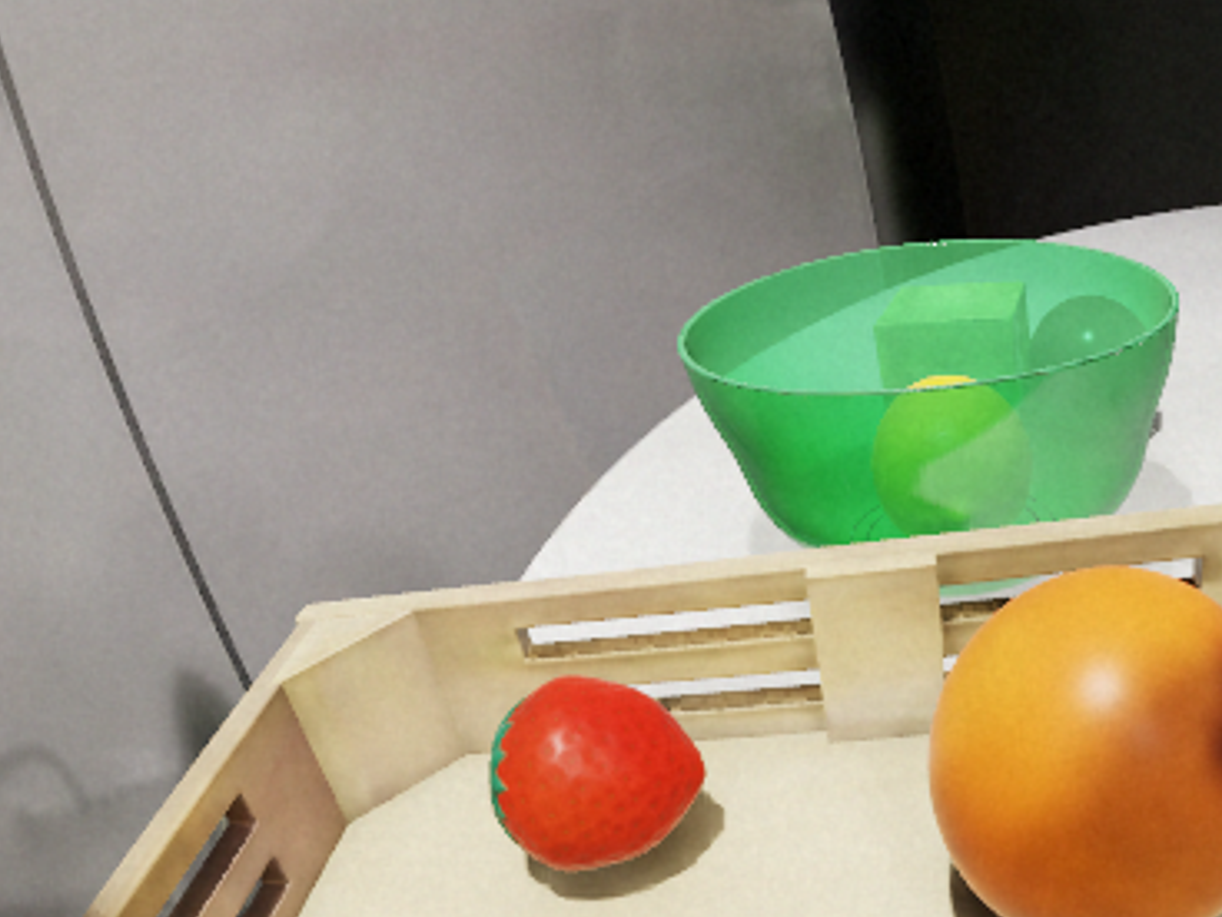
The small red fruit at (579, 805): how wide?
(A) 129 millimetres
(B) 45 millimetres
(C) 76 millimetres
B

